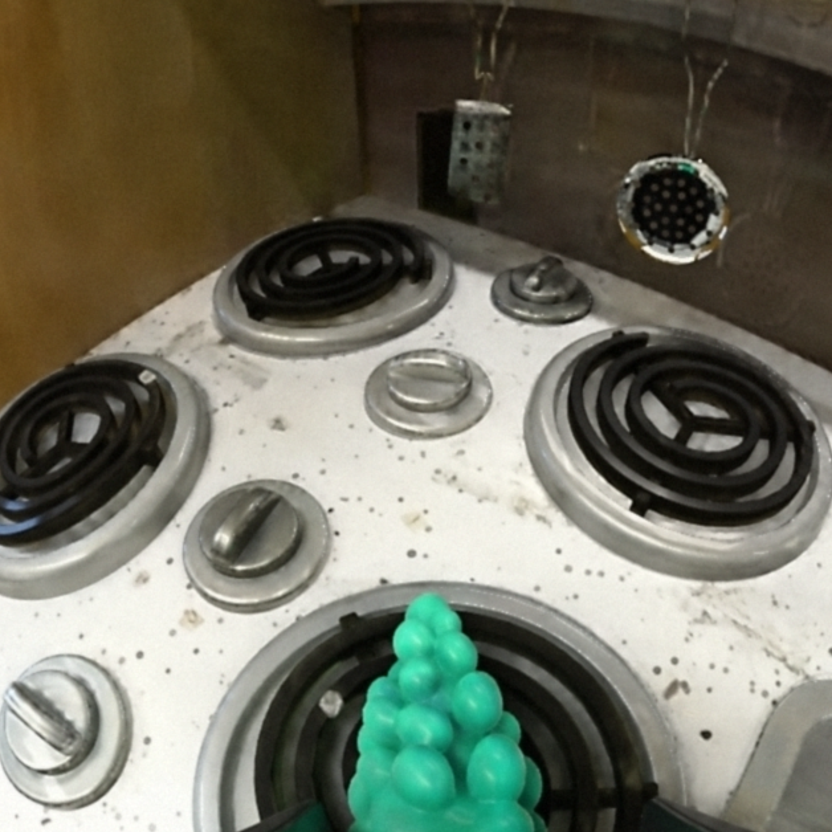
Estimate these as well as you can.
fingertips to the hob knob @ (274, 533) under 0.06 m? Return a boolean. false
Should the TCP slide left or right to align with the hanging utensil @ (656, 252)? right
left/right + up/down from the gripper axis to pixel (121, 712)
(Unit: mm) left 109, down 18
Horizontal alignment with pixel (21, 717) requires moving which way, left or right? left
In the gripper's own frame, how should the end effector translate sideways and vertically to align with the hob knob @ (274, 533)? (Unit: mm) left 67, up 17
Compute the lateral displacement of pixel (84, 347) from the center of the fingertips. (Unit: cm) left 21.4
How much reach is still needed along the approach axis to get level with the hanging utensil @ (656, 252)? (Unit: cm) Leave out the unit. 16.8
